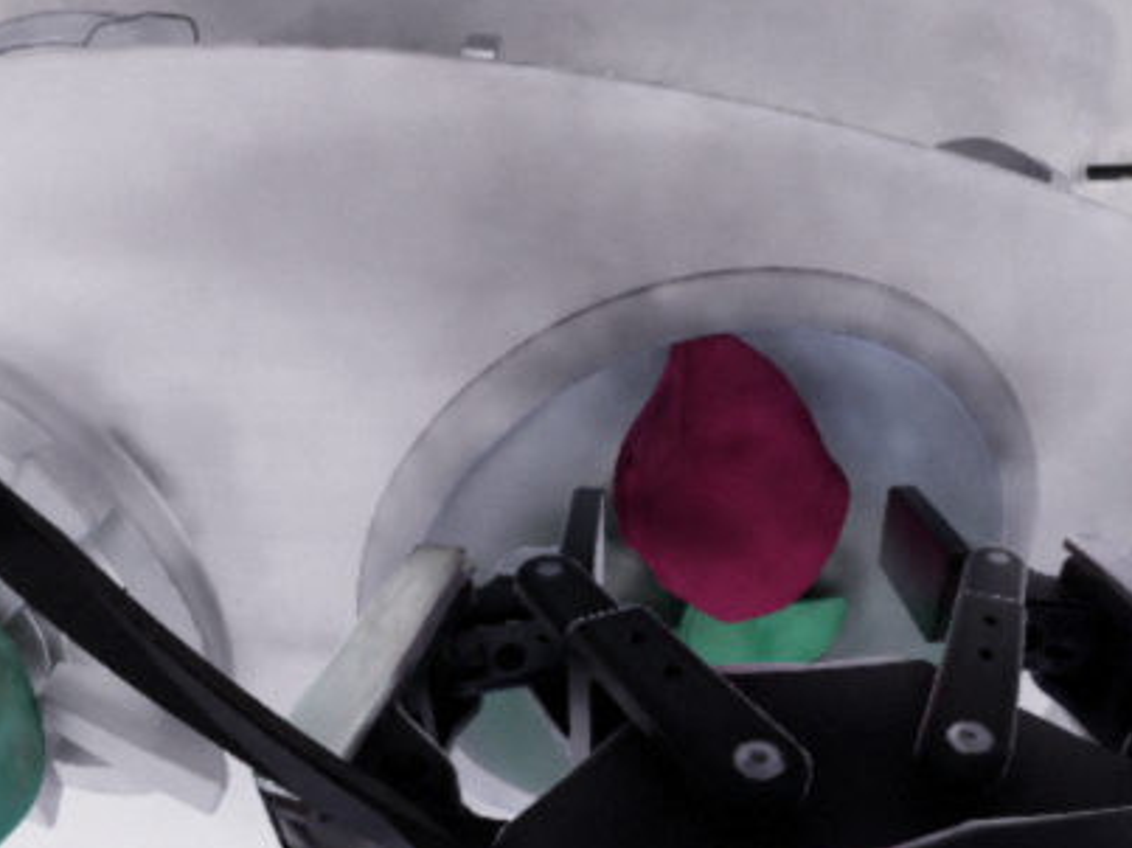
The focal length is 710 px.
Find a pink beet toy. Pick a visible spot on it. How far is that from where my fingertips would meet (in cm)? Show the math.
Where the fingertips would meet: at (743, 512), depth ≈ 16.9 cm
Pink beet toy: at (754, 464), depth ≈ 14.9 cm
Ahead = object depth - fingertip depth = 14.9 - 16.9 = -2.0 cm
Right of the fingertips ≈ -0.2 cm
Down from the fingertips ≈ -1.5 cm
Total distance = √(ahead² + right² + down²) = √((-2.0)² + (-0.2)² + (-1.5)²) = 2.5 cm
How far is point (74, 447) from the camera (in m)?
0.11
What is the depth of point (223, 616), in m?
0.13
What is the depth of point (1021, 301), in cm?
12.9
